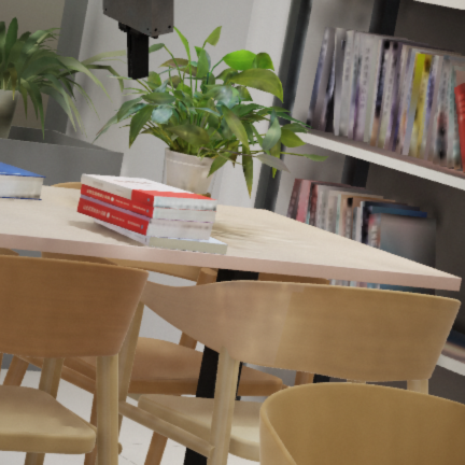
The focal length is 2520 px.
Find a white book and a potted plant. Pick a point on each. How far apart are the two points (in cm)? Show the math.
White book: at (178, 242), depth ≈ 442.5 cm
Potted plant: at (235, 125), depth ≈ 457.4 cm
Difference in the image plane ≈ 24.0 cm
Depth difference = 457.4 - 442.5 = 14.9 cm
Straight-line distance = √(difference in the image plane² + depth difference²) = √(24.0² + 14.9²) = 28.2 cm
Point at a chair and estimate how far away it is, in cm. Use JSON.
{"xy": [70, 299], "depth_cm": 411.4}
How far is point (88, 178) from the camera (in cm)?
452.8
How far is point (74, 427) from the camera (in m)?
4.307
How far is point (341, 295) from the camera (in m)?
4.360
